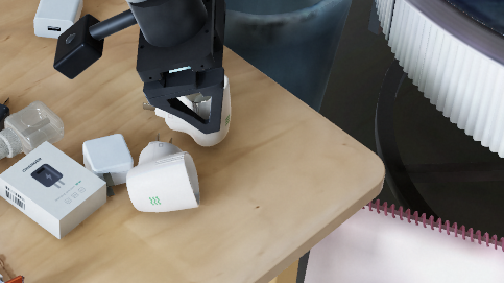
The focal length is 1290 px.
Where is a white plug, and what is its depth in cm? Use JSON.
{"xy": [151, 181], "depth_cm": 106.9}
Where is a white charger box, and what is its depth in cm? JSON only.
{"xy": [69, 196], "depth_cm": 107.1}
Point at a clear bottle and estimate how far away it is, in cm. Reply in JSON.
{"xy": [30, 124], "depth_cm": 113.0}
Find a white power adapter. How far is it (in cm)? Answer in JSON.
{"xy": [56, 7], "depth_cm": 125.7}
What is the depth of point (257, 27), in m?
1.468
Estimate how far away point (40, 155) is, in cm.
110.6
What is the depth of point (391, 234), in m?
1.368
